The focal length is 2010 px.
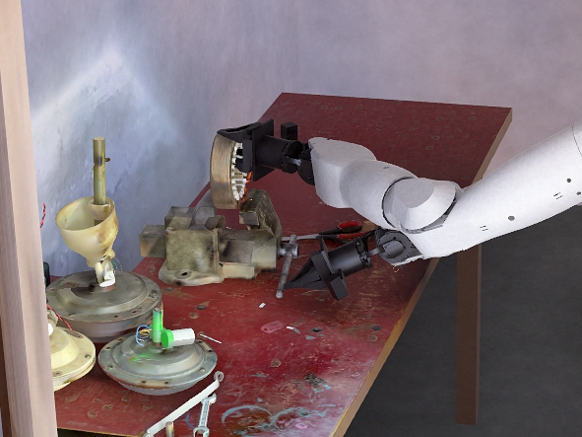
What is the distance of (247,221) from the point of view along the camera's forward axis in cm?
379.4

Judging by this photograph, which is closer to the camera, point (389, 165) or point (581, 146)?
point (581, 146)

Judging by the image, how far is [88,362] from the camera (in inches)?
136.74

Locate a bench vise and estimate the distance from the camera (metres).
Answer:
(182, 243), 3.851 metres

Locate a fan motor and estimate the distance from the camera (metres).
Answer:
[83,222], 3.654 metres

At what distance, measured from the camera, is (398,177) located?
133.55 inches

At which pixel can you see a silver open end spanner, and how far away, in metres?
(204,431), 3.347 metres

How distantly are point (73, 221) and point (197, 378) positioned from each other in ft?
1.366

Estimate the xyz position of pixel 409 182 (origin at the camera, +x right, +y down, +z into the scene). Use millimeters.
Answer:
(195, -59, 3324)

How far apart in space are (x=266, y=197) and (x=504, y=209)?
78.1 cm

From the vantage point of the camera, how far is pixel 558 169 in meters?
3.127

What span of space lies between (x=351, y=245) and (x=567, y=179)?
0.685 metres

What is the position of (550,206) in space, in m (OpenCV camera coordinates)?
(0.408, -0.019, 3.157)

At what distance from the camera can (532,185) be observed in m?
3.145

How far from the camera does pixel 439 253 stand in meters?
3.277

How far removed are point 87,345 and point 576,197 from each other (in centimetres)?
92.6

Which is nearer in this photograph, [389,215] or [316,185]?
[389,215]

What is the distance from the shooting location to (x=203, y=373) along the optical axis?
3444mm

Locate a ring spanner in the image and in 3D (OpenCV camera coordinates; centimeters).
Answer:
(182, 407), at (-18.3, 32.0, 340.6)

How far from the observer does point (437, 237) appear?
3.251 meters
